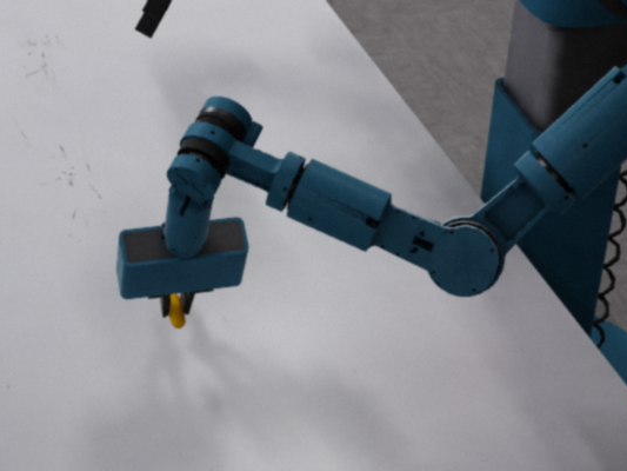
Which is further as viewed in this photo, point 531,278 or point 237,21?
point 237,21

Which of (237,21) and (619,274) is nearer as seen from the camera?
(237,21)

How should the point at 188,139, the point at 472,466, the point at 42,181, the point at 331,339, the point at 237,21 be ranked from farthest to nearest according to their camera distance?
the point at 237,21 > the point at 42,181 > the point at 331,339 > the point at 472,466 > the point at 188,139

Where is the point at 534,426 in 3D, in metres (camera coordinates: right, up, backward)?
(0.255, -0.221, -2.247)

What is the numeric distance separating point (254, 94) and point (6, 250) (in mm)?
490

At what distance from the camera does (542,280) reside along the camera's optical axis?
2465 millimetres

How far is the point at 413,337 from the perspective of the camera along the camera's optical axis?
2.363 m

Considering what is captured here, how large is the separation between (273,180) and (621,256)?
177.5cm

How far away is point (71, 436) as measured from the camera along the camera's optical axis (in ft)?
7.198

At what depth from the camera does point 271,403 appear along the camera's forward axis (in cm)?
225.5

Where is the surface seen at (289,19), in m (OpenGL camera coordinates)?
(-0.036, 0.327, -2.944)

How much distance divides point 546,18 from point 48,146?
71.1 cm

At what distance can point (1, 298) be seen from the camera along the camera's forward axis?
93.77 inches

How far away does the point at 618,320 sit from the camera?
3.539 m

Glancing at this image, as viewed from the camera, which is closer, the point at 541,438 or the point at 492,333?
the point at 541,438

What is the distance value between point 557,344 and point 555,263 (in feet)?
1.008

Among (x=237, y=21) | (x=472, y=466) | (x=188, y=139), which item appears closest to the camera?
(x=188, y=139)

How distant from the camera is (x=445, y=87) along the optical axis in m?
4.134

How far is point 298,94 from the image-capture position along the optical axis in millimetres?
2779

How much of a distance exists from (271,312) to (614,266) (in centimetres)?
142.3

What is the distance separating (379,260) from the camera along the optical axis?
248.1 centimetres

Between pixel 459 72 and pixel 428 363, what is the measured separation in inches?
76.16

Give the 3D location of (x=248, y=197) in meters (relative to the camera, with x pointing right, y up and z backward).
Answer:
(-0.086, 0.051, -2.576)
